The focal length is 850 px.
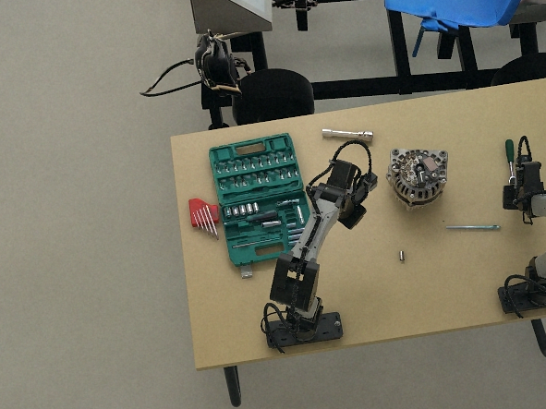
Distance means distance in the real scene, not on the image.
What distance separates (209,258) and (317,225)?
1.854 feet

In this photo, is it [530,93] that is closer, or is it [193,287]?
[193,287]

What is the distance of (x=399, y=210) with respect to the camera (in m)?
2.406

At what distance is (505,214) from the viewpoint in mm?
2385

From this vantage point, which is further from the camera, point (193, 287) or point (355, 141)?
point (193, 287)

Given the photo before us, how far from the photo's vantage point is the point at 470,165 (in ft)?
8.091

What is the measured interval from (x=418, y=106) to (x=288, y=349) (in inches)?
33.78

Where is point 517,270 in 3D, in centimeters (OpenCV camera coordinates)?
(65.9, 17.9, 230.2)

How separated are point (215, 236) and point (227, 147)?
287 mm

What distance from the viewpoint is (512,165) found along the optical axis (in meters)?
2.446

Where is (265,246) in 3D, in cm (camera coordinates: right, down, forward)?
(-2.1, 11.6, 235.6)

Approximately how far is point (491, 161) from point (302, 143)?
55.0 cm

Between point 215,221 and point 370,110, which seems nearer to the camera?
point 215,221

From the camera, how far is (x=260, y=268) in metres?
2.341

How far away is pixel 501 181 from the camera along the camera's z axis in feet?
7.993

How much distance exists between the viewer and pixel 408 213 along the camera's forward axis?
7.876ft

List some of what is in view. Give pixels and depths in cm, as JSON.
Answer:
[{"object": "silver alternator", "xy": [410, 189], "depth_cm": 229.1}, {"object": "large socket", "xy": [368, 136], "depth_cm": 250.0}]

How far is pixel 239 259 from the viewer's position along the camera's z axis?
7.647 feet
